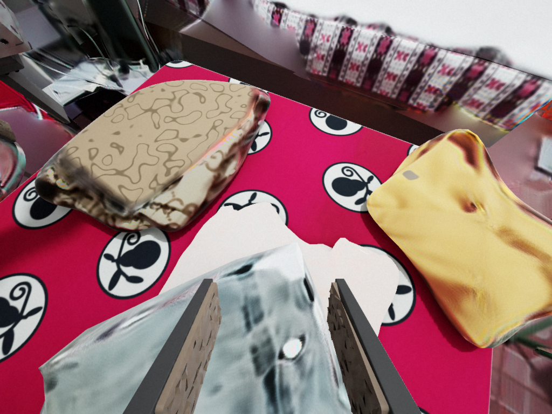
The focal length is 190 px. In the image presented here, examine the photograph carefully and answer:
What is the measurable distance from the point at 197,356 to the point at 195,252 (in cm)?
24.7

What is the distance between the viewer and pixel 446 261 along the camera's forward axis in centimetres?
26.0

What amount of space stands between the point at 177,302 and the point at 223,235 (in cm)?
12.9

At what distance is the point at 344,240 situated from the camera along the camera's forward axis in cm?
30.0

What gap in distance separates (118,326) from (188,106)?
379mm

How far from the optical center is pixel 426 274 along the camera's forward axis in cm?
28.1

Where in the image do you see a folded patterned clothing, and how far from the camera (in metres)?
(152, 130), 0.362 metres

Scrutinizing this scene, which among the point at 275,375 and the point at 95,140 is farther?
the point at 95,140

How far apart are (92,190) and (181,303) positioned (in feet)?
0.88

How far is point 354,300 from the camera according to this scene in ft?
0.25

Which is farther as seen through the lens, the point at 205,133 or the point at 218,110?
the point at 218,110

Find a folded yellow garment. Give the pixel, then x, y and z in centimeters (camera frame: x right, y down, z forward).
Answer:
[465,273], at (24.7, 8.6, 24.9)

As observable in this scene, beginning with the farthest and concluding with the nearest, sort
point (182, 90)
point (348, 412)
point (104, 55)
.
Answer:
point (104, 55) → point (182, 90) → point (348, 412)

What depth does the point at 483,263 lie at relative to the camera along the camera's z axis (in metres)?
0.26

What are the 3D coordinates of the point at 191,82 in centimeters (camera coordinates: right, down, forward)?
(-18.5, -27.3, 42.0)

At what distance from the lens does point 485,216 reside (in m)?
0.28

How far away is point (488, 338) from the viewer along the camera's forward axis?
0.770ft

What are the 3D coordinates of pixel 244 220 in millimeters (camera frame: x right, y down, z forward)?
(-53, 22, 320)

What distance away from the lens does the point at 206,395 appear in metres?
0.18
